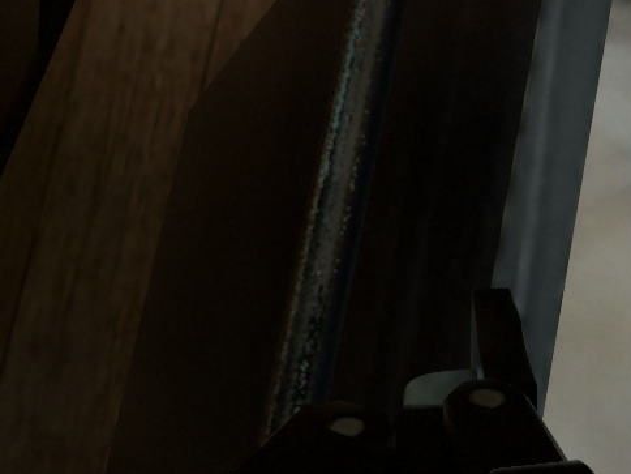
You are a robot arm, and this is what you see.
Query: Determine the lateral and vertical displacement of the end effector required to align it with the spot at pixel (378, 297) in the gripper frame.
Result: left: 4.2 cm and down: 3.7 cm
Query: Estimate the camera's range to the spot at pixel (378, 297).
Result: 27.9 cm
